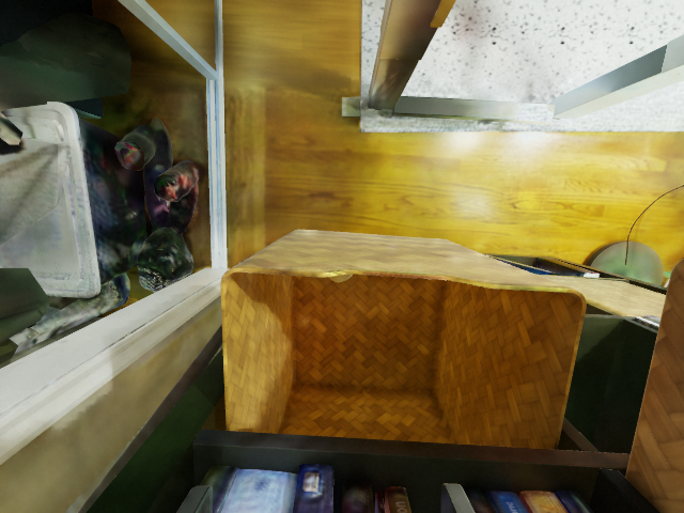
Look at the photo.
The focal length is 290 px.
Operator: Can you tell if the slim dark book at (579, 506) is closer to the camera than pixel (424, 108)? Answer in JSON.
Robot: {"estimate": true}
Operator: What's the depth of pixel (394, 373) in this frame? Answer in inches. Answer in JSON.
Robot: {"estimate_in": 23.9}
Operator: Distance from the slim dark book at (579, 506) to pixel (633, 102)? Answer in inches. Answer in JSON.
Robot: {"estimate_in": 62.9}
Operator: Camera-to-pixel (633, 102) range? Answer in inches. Answer in JSON.
Robot: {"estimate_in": 46.1}
Operator: Please report the distance between the lens and pixel (110, 275). Answer in inches. Answer in JSON.
Robot: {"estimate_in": 42.3}
Operator: Work out which of pixel (622, 437) and pixel (638, 143) is closer to the camera. Answer in JSON.
Robot: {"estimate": "pixel (622, 437)"}
Operator: How far away does pixel (187, 99) sit from the point where this was shot? Answer in inches. Answer in JSON.
Robot: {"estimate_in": 47.3}
Operator: Distance of pixel (638, 143) relative to pixel (424, 108)? Answer in inches. Answer in JSON.
Robot: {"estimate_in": 36.8}
